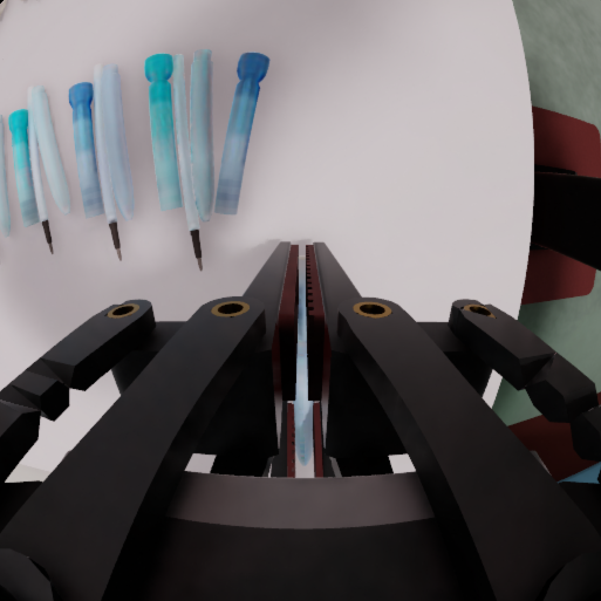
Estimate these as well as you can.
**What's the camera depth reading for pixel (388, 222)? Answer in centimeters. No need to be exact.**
~14 centimeters

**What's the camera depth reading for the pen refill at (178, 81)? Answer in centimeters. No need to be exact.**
~11 centimeters

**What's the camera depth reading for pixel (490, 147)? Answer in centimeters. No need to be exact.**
~12 centimeters

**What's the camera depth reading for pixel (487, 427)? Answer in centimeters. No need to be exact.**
~2 centimeters

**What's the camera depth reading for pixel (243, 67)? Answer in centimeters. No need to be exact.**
~10 centimeters

